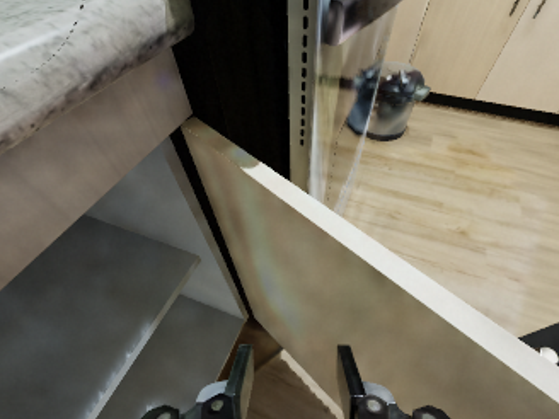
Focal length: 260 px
The spot at (x=150, y=123) is how far from the camera? (Unit: centimetres)
Answer:
approx. 25.0 centimeters
The cabinet door at (x=445, y=343) or the spot at (x=21, y=382), farther from camera?
Answer:
the spot at (x=21, y=382)
Does the spot at (x=41, y=283) appear closer to the camera than the spot at (x=28, y=367) in this picture? (Y/N)
Answer:
N
How much distance separates the camera from the spot at (x=183, y=34)? (Unit: centimetres)
Answer:
approx. 22.1 centimeters
what is distance of the spot at (x=314, y=413) to the camera
(Unit: centimetres)
Answer:
approx. 67.9 centimeters
Roughly how far is the spot at (x=41, y=283) from the cabinet door at (x=445, y=343) in the actual scene? (Unit: centimetres)
Answer:
approx. 61.5 centimeters
The spot at (x=259, y=89) — depth? (Unit: centimetres)
Answer:
approx. 24.8 centimeters
